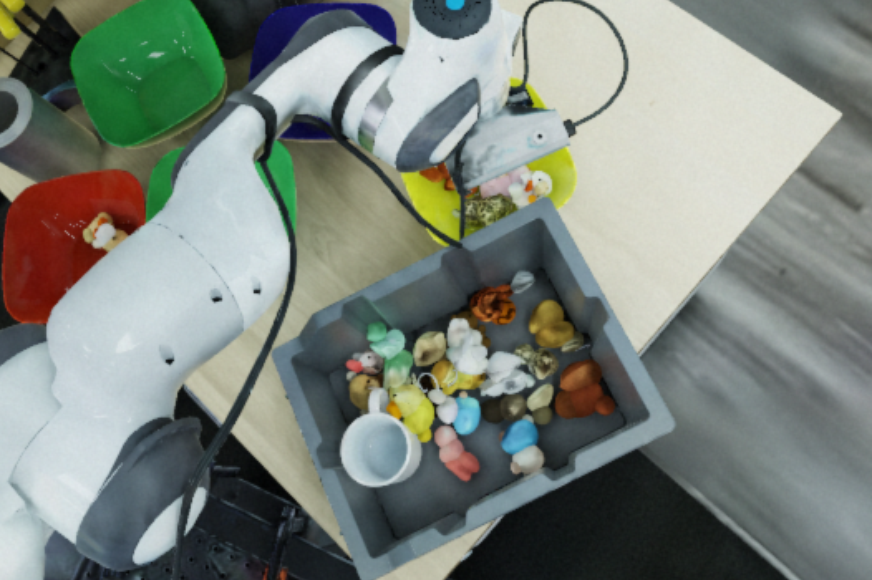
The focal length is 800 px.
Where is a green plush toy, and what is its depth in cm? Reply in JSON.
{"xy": [393, 363], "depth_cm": 93.2}
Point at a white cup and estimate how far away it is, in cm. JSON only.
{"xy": [385, 463], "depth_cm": 95.7}
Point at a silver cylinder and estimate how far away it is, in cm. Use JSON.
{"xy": [60, 148], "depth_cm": 106.8}
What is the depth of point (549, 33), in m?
1.10
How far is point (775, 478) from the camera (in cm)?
171.6
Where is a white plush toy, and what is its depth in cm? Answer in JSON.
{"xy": [461, 342], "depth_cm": 93.1}
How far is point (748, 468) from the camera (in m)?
1.73
